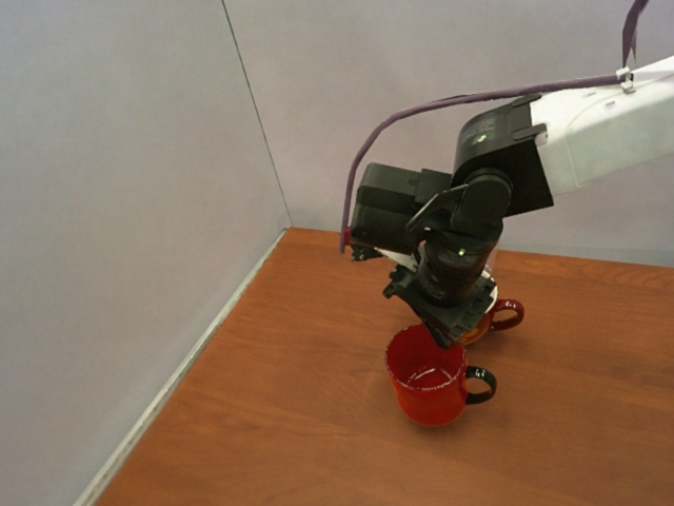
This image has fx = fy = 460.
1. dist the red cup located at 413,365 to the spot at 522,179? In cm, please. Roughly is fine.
The distance is about 32 cm.
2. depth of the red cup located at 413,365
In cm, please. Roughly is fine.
The depth is 58 cm.
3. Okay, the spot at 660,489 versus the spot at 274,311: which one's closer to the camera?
The spot at 660,489, I think.
